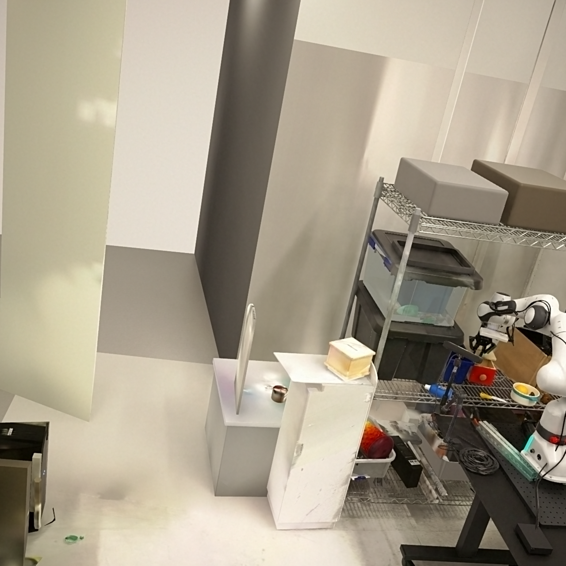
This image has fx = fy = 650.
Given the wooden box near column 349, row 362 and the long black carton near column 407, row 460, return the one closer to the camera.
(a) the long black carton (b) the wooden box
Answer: (b)
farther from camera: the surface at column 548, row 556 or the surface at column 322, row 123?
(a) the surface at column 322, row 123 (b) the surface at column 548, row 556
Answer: (a)
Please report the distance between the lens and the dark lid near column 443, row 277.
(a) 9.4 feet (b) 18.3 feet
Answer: (a)
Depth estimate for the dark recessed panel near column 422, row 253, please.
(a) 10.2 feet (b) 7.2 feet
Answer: (a)
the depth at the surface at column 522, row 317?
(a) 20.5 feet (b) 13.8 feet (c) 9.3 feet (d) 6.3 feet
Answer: (c)
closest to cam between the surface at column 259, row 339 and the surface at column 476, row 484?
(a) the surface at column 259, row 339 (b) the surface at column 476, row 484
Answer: (b)
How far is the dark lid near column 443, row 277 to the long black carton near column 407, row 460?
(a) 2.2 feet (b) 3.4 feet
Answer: (b)
